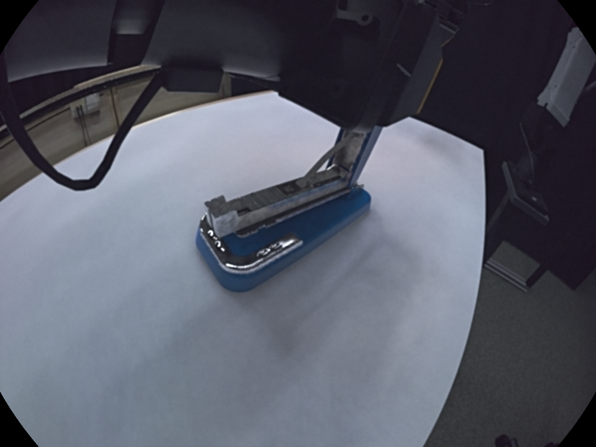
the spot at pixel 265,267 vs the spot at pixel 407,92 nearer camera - the spot at pixel 407,92
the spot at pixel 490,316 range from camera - 30.3 inches
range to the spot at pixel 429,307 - 4.9 inches
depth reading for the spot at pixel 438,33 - 2.6 inches
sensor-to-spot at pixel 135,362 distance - 3.3 inches
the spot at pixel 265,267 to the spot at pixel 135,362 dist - 3.5 inches
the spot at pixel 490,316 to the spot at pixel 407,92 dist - 46.7 inches
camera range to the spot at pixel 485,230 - 16.0 inches
